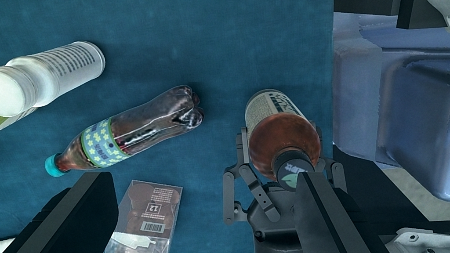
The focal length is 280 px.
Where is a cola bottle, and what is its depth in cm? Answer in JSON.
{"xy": [153, 114], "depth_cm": 35.5}
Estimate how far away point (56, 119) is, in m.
0.419
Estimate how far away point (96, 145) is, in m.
0.368
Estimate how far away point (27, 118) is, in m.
0.419
